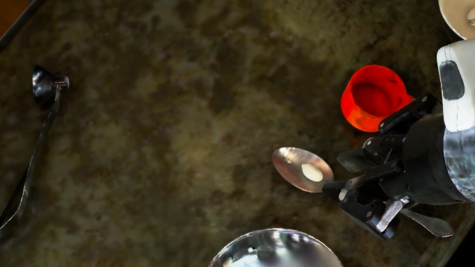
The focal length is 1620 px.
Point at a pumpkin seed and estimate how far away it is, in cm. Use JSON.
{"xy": [307, 170], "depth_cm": 143.7}
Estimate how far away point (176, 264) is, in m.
1.41
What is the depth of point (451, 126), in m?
1.23
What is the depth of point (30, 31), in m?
1.53
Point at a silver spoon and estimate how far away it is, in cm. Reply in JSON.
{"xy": [295, 176], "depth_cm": 143.6}
